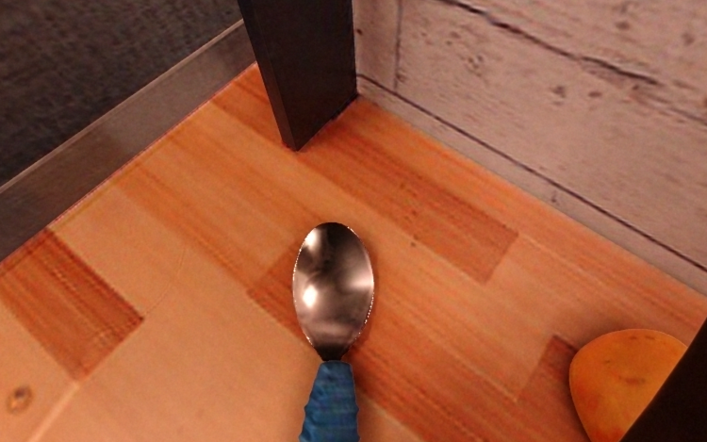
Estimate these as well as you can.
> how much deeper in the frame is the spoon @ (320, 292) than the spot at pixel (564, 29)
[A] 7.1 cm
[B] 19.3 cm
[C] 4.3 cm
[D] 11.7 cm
C
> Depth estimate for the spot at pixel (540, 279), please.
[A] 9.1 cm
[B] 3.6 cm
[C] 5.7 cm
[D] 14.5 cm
D
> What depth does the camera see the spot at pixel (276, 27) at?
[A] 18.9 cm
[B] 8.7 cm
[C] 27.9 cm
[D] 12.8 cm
D
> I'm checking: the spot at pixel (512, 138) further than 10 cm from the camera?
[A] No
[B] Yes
B
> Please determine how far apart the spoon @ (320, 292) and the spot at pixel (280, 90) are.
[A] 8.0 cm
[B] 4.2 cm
A
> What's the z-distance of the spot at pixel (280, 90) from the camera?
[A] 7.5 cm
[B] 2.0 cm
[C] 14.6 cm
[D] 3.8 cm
C
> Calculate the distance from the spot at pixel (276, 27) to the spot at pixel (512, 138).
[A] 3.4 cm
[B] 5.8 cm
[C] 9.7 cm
C
